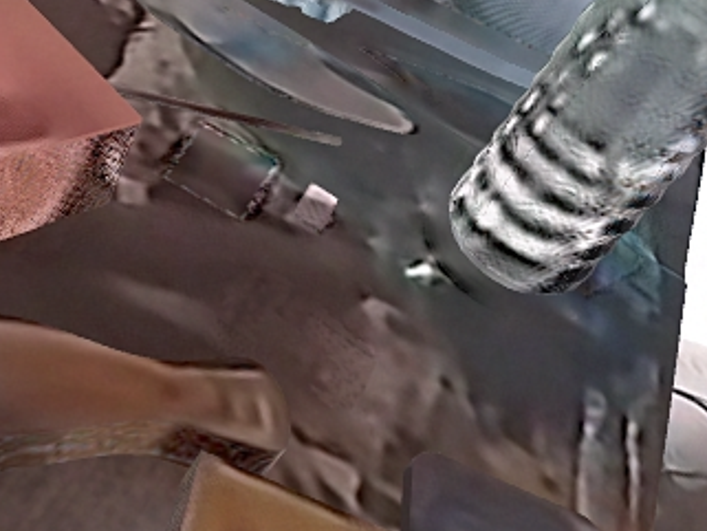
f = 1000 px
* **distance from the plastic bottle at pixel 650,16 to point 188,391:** 19.2 cm
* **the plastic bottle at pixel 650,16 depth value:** 34.1 cm
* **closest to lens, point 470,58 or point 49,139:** point 49,139
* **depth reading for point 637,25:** 34.3 cm
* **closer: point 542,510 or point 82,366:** point 82,366
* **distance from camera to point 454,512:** 30.5 cm
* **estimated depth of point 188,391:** 27.7 cm
